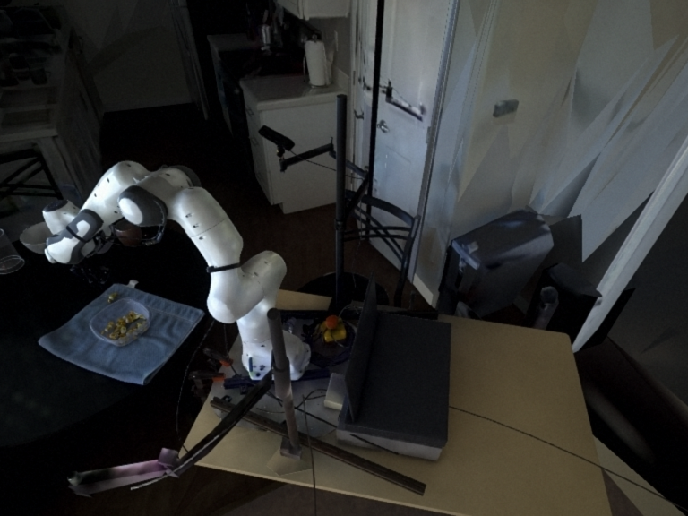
distance camera to the clear container located at (127, 303):
5.1 ft.
3D distance between the blue towel located at (133, 358) and the clear container located at (127, 303):
0.7 ft.
measured depth of the chair located at (9, 157):
7.5 ft.
depth of the dark grey machine located at (415, 408):
3.8 ft.
